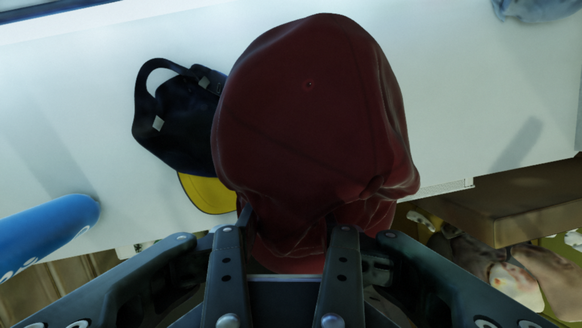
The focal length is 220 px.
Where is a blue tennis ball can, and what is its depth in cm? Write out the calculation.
Location: (48, 233)
Opposite edges: (28, 208), (54, 251)
Apparent size = √((54 - 28)² + (251 - 208)²) = 50 px
True size ≈ 7.0 cm
Distance from the camera = focal length × true size / apparent size = 220 × 7.0 / 50 = 30.8 cm
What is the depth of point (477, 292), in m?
0.066
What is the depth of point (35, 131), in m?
0.385
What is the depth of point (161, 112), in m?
0.380
